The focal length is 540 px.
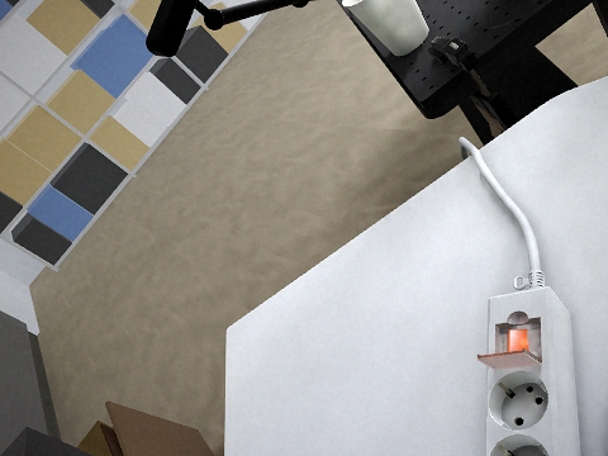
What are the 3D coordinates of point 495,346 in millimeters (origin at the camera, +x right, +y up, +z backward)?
(137, -85, -378)

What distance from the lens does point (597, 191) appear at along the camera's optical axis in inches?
17.56

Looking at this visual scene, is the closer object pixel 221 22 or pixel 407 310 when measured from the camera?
pixel 407 310

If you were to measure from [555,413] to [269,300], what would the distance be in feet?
1.331

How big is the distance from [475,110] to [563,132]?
2.366 feet

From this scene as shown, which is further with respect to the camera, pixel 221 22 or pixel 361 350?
pixel 221 22

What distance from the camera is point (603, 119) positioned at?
0.488 meters

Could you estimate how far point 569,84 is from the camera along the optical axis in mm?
1048

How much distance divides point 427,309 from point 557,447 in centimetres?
19.4

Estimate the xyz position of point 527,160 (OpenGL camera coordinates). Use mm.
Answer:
(221, 67, -522)

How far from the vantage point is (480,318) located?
450mm

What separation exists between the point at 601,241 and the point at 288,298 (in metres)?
0.355

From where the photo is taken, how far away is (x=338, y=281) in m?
0.607

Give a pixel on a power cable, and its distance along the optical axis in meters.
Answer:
[462,145], 0.593 meters

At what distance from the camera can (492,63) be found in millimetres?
638

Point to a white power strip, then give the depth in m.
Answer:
[516, 392], 0.366 m

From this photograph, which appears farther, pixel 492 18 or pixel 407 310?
pixel 492 18

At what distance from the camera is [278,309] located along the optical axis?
65.3 cm

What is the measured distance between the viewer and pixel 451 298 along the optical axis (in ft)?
1.587
